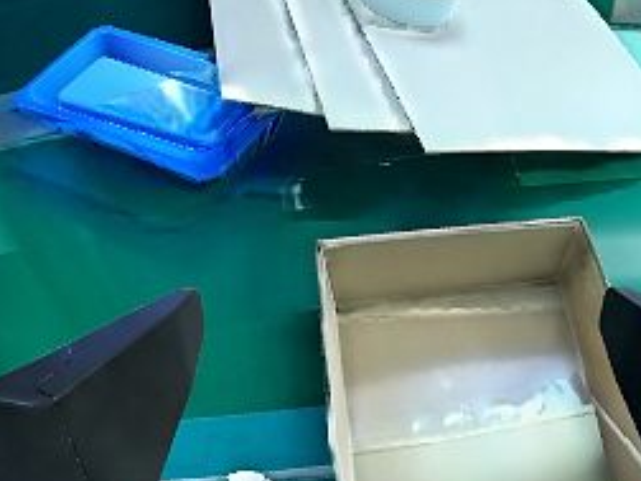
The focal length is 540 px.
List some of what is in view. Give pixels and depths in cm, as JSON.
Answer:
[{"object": "flat white sheets", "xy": [288, 44], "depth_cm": 44.4}]

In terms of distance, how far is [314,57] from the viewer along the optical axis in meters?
0.427

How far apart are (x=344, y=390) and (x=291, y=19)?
1.051ft

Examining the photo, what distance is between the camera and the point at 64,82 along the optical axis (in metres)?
0.488

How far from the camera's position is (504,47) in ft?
1.490

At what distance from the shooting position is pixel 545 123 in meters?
0.408

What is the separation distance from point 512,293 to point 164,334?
1.144 feet

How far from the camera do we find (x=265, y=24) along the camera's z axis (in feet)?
1.507

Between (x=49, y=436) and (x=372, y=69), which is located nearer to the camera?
(x=49, y=436)

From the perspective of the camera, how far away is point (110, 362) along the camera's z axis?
75 mm

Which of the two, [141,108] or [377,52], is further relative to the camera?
[141,108]

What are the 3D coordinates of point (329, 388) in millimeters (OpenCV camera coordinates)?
(5, 84, 303)

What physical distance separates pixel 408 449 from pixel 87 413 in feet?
1.016

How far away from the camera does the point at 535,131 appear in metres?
0.401

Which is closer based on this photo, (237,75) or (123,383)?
(123,383)

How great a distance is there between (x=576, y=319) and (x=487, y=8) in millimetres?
309

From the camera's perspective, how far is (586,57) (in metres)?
0.472

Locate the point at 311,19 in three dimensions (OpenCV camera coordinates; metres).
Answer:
(-0.010, -0.194, 0.452)
